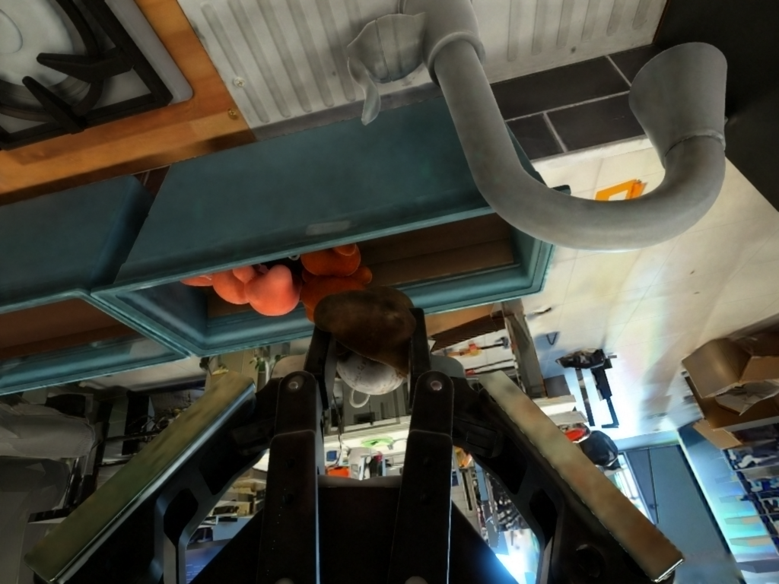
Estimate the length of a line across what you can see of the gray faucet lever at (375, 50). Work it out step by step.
True size ~ 3.6 cm
Edges: (358, 36), (405, 76)
Apparent size = sqrt((405 - 358)**2 + (76 - 36)**2) = 62 px
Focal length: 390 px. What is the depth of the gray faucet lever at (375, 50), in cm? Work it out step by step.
Depth = focal length * true size / apparent size = 390 * 3.6 / 62 = 22.6 cm
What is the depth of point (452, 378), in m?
0.131
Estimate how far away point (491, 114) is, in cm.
17.6
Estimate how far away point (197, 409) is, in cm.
10.9
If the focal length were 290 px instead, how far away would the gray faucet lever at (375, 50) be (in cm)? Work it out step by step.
Depth = focal length * true size / apparent size = 290 * 3.6 / 62 = 16.8 cm
